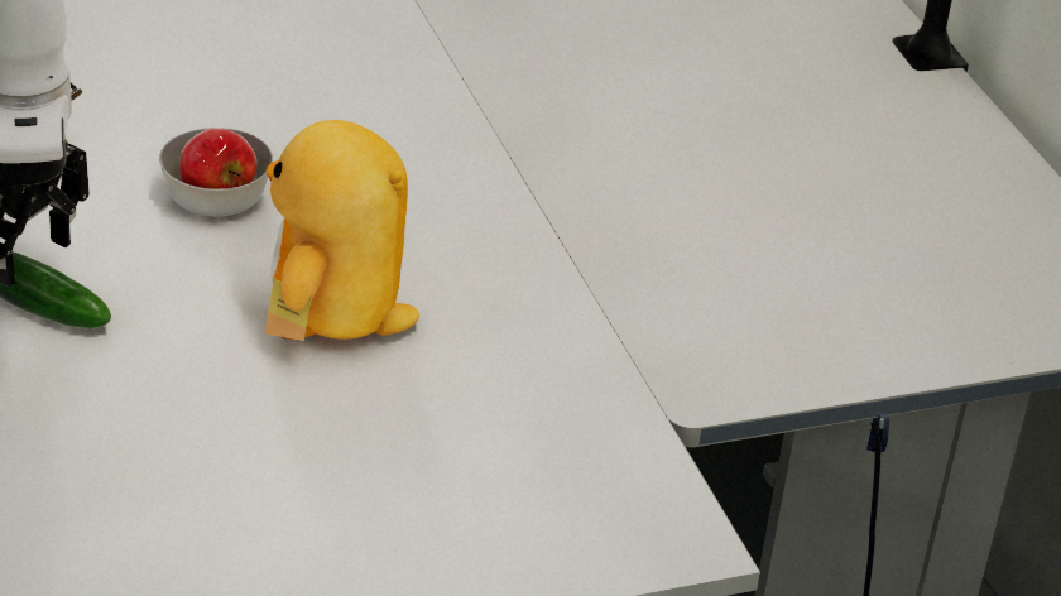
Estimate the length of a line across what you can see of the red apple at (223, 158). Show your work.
Physical span ≈ 8.1 cm
Opposite edges: (179, 158), (256, 158)
Span in the image = 256 - 179 = 77 px
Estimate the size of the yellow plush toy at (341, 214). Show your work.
Physical span ≈ 22.0 cm
Opposite edges: (341, 120), (341, 339)
Span in the image = 339 - 120 = 219 px
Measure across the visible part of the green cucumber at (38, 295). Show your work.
Physical span ≈ 5.0 cm
Opposite edges: (31, 314), (51, 267)
Span in the image = √((51 - 31)² + (314 - 267)²) = 51 px
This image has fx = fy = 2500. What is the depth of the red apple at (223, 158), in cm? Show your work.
Distance from the camera = focal length × physical span / span in the image = 2500 × 8.1 / 77 = 263.0 cm
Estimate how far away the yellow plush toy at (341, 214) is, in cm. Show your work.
Distance from the camera = focal length × physical span / span in the image = 2500 × 22.0 / 219 = 251.1 cm
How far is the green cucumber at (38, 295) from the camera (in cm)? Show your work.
Distance from the camera = focal length × physical span / span in the image = 2500 × 5.0 / 51 = 245.1 cm
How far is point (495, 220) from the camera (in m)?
2.65
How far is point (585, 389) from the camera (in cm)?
243.2
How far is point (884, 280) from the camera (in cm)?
260.9
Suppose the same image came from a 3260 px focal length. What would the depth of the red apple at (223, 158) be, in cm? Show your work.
Distance from the camera = focal length × physical span / span in the image = 3260 × 8.1 / 77 = 342.9 cm
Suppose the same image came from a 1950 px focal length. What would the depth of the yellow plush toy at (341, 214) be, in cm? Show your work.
Distance from the camera = focal length × physical span / span in the image = 1950 × 22.0 / 219 = 195.9 cm
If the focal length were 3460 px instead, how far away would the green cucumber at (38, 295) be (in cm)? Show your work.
Distance from the camera = focal length × physical span / span in the image = 3460 × 5.0 / 51 = 339.2 cm
